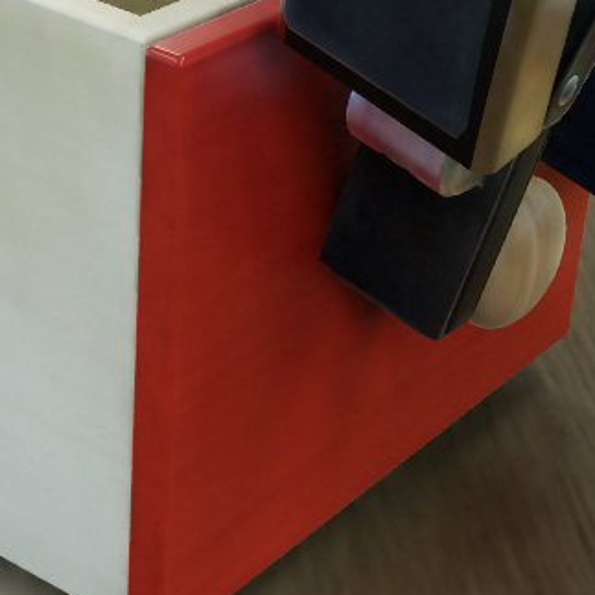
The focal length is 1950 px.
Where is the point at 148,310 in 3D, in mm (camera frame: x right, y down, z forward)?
(-18, 2, 243)

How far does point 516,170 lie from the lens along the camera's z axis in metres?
0.243

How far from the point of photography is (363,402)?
11.50 inches

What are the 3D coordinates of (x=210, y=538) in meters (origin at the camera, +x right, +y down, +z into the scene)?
(-0.012, 0.033, 0.269)

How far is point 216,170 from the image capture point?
23.8cm

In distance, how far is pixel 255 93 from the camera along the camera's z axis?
0.783ft

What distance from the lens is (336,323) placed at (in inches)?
10.88

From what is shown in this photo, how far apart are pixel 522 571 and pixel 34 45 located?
11.8 centimetres

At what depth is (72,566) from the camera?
274 millimetres

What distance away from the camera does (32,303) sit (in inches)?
10.16

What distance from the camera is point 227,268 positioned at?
0.248 m

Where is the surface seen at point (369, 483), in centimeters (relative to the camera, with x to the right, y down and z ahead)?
(1.1, 2.9, 30.3)

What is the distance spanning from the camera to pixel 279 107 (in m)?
0.244
